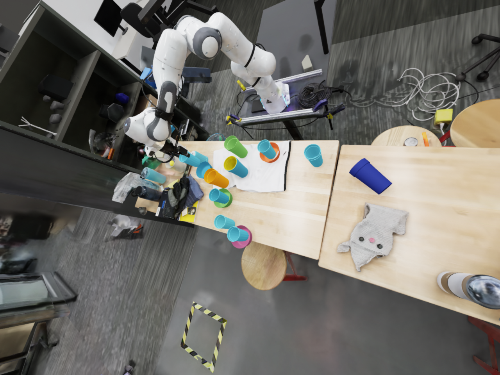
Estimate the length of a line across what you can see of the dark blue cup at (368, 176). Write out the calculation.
Real size: about 15.0 cm
Edges: (355, 164), (383, 190)
Size in pixels = sqrt((383 - 355)^2 + (190 - 164)^2) = 38 px
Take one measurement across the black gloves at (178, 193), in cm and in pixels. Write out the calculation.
Real size: about 29.6 cm
Edges: (172, 218), (183, 176)
Size in pixels = sqrt((183 - 172)^2 + (218 - 176)^2) = 43 px
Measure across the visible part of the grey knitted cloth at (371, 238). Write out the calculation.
Real size: about 27.2 cm
Edges: (355, 265), (391, 208)
Size in pixels = sqrt((391 - 355)^2 + (265 - 208)^2) = 67 px
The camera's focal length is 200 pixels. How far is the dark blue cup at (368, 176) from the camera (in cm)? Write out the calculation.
Depth = focal length * real size / size in pixels = 200 * 15.0 / 38 = 78.9 cm
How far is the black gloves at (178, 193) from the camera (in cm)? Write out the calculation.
Depth = focal length * real size / size in pixels = 200 * 29.6 / 43 = 137.7 cm
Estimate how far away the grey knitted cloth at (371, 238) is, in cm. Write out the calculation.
Depth = focal length * real size / size in pixels = 200 * 27.2 / 67 = 81.2 cm
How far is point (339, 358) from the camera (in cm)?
155.1
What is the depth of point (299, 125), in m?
2.336
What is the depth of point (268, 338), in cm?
183.1
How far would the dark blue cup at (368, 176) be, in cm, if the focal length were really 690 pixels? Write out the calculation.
Depth = focal length * real size / size in pixels = 690 * 15.0 / 38 = 272.4 cm
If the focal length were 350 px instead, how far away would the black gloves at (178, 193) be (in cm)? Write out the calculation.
Depth = focal length * real size / size in pixels = 350 * 29.6 / 43 = 240.9 cm
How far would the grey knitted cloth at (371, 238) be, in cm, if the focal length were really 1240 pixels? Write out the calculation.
Depth = focal length * real size / size in pixels = 1240 * 27.2 / 67 = 503.4 cm
